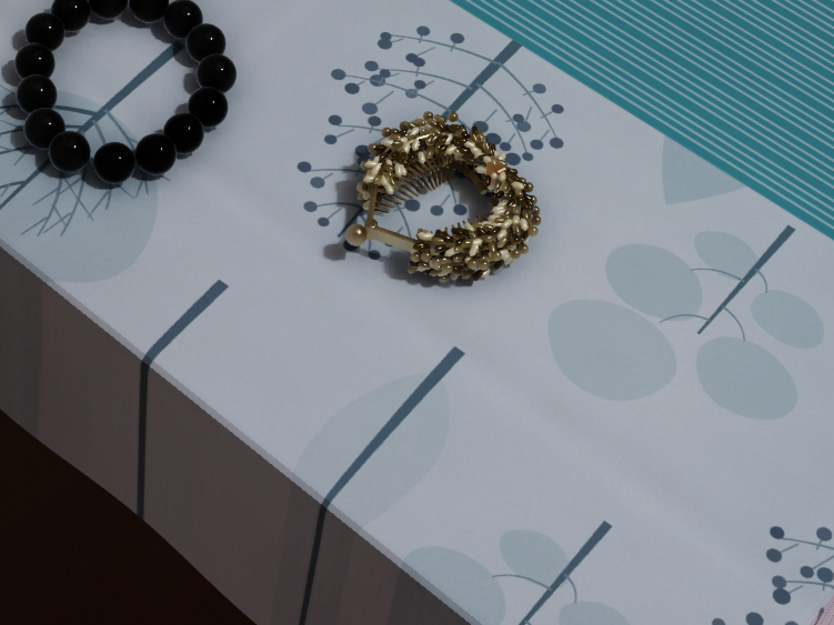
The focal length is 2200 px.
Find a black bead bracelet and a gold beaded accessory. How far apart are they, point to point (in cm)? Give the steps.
Black bead bracelet: pixel (117, 154), depth ≈ 80.5 cm
Gold beaded accessory: pixel (515, 201), depth ≈ 80.0 cm
Gap across the image ≈ 14.6 cm
Depth gap = 80.5 - 80.0 = 0.5 cm
Distance = sqrt(gap across the image^2 + depth gap^2) = sqrt(14.6^2 + 0.5^2) = 14.6 cm
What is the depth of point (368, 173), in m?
0.80
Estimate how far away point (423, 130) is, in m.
0.81
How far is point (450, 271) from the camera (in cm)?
78.7
